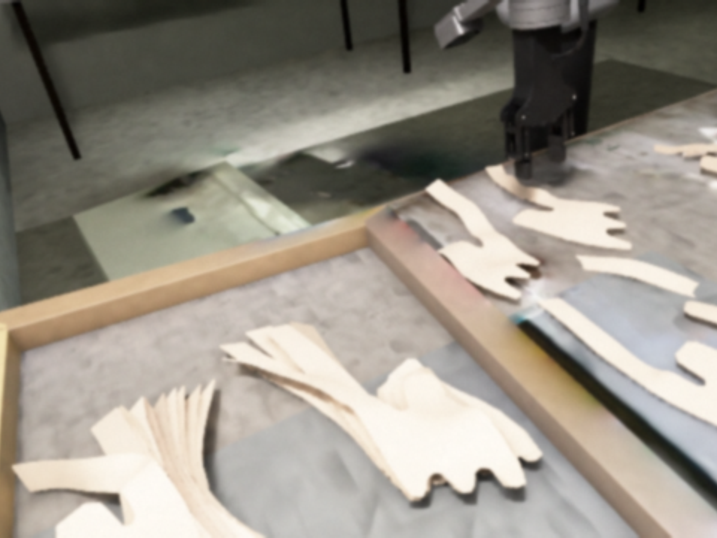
For this photo, is the surface at <405, 244> or the surface at <477, 319> closer to the camera?
Answer: the surface at <477, 319>
What distance is the surface at <499, 0> from the camera at?
Answer: approx. 62.3 centimeters
Estimate depth: the surface at <171, 513>.
Answer: approx. 35.3 centimeters
I need the actual distance from the surface at <407, 438> to the surface at <562, 226>, not the on-screen one.
Answer: approx. 33.2 centimeters
Checking: how far is the surface at <562, 226> from my camera right now?
Answer: approx. 63.0 centimeters
Depth to the surface at <407, 438>, please.
Answer: approx. 39.8 centimeters
the depth at the surface at <456, 392>?
Answer: approx. 44.4 centimeters
